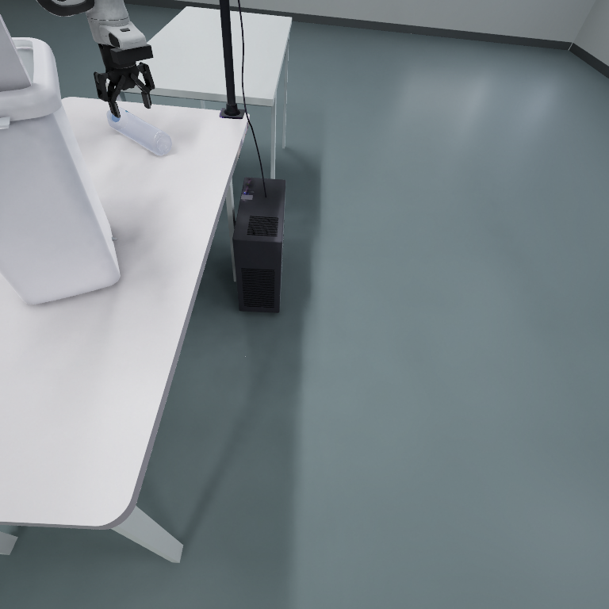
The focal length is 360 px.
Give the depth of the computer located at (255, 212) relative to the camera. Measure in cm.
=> 141.3cm
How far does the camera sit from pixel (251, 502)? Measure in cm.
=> 114.0cm
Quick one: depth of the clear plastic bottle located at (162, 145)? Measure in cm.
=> 99.5cm
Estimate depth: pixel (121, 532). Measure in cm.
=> 65.2cm
